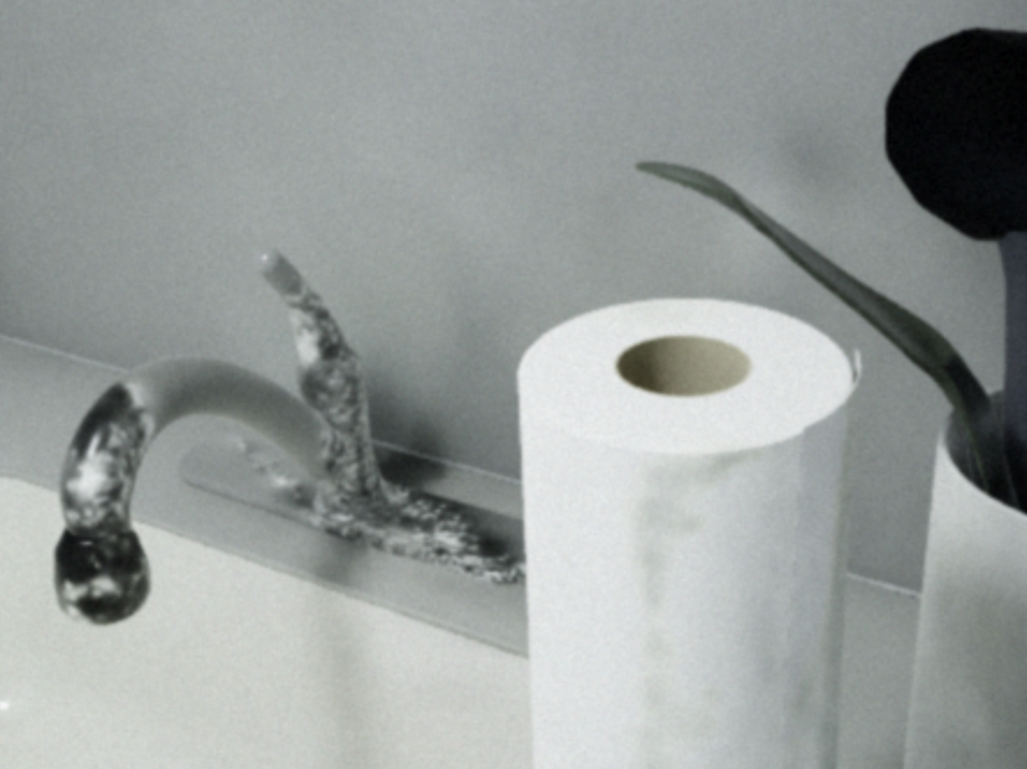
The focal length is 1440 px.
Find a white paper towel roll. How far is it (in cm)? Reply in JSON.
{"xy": [629, 580], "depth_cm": 40.2}
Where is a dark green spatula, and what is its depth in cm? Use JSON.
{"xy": [916, 346], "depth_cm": 51.5}
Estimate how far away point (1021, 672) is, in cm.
52.9
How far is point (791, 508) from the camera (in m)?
0.393
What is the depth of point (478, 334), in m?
0.862
